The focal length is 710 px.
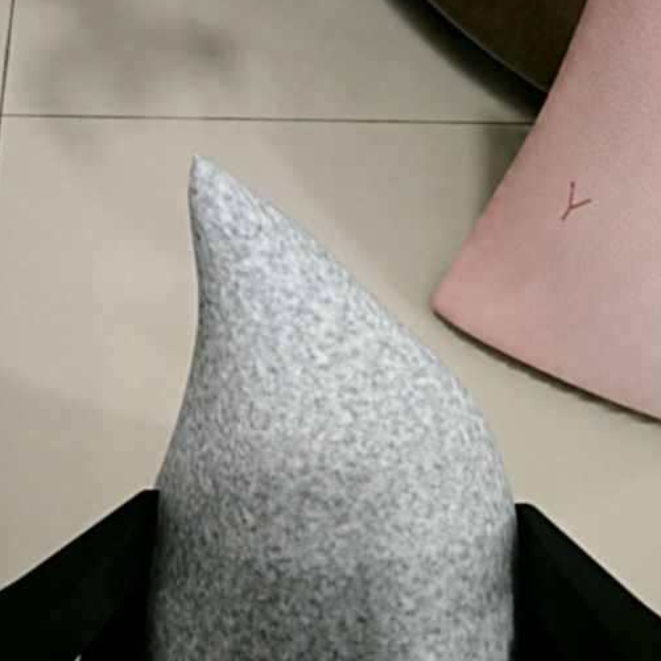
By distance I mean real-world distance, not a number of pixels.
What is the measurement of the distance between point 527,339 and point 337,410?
446mm

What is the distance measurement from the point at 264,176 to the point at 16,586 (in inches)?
21.57

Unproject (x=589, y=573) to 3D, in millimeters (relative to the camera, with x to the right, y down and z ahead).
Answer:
(31, 29, 86)

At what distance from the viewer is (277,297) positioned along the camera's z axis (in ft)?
0.276

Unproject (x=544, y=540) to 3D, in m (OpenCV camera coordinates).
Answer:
(0.029, 0.028, 0.096)

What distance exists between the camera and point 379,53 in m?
0.665

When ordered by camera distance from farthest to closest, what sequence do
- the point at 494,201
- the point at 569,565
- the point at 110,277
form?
the point at 110,277, the point at 494,201, the point at 569,565

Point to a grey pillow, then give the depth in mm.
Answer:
(298, 511), 88 mm

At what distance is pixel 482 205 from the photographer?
0.619 metres

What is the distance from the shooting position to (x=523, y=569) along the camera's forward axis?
104 millimetres

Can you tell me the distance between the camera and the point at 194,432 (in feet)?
0.318

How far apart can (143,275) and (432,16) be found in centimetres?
38.1

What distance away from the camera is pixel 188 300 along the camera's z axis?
55.6cm

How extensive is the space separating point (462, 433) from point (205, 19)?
2.126 ft

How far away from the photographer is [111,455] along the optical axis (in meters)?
0.508

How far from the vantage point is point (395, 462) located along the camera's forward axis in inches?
3.61

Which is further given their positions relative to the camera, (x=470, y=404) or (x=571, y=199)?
(x=571, y=199)

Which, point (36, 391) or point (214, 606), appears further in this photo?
point (36, 391)
